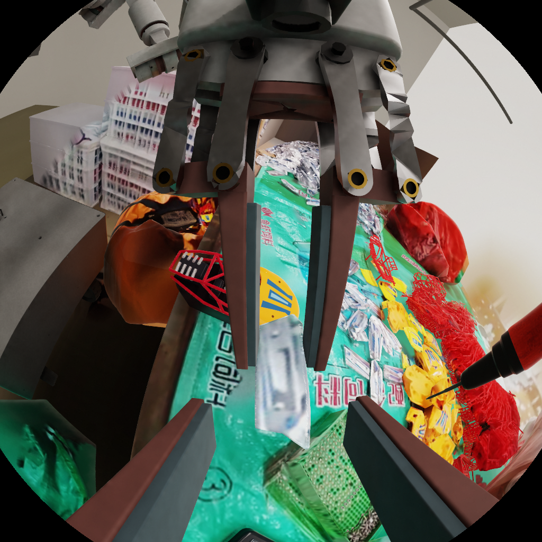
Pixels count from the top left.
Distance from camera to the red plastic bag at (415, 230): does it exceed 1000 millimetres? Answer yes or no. no
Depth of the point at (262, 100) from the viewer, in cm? About 6.0 centimetres.
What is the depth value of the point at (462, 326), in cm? 35.9 centimetres from the camera.
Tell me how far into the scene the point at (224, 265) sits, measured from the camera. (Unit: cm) About 6.9 centimetres from the camera.
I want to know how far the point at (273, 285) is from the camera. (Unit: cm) Roughly 20.4 centimetres.
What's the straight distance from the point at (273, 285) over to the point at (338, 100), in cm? Around 16.7 centimetres, point to point.
